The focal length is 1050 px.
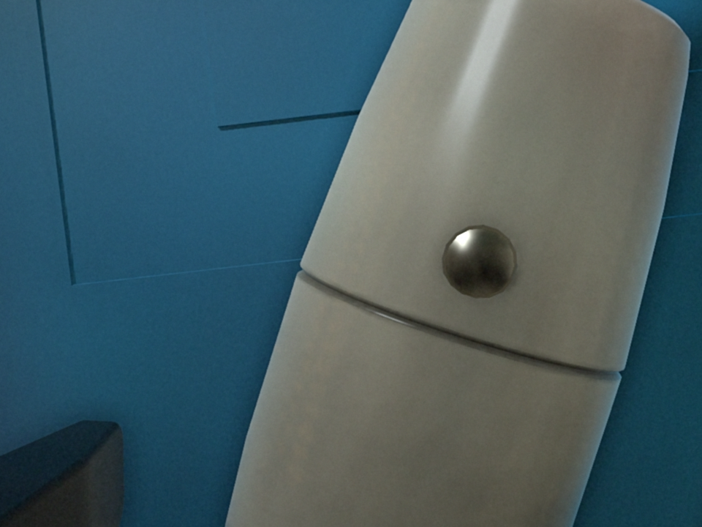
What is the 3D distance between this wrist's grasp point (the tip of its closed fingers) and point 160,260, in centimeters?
4.6

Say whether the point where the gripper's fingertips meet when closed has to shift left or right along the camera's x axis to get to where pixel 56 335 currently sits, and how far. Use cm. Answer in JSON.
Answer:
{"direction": "left", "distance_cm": 4.5}

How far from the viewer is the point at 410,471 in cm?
9.5

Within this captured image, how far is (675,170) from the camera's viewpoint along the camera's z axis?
131 mm

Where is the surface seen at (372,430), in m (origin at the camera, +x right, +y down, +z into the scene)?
(0.002, 0.015, 0.096)

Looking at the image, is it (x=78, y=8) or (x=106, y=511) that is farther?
(x=78, y=8)

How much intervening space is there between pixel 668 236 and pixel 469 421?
0.049 m

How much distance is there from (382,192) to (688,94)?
5.2cm

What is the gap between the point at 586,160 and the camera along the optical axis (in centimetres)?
9.5

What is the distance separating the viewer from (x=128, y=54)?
0.132m

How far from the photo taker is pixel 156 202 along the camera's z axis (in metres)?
0.132

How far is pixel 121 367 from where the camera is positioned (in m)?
0.133

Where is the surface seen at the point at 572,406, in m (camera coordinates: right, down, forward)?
(0.021, 0.013, 0.098)

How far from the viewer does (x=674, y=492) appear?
132 millimetres

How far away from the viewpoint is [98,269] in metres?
0.133

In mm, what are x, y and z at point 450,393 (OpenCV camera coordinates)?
(9, 12, 95)

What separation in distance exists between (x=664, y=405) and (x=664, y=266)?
1.7 centimetres

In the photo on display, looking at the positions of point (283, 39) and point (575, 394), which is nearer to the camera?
point (575, 394)

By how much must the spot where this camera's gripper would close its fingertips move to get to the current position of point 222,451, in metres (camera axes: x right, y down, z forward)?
(-0.024, 0.001, 0.023)

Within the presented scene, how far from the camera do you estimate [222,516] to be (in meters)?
0.133

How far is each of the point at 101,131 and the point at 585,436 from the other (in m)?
0.071

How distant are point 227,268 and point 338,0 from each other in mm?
36

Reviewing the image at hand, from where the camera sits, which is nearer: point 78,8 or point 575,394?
point 575,394
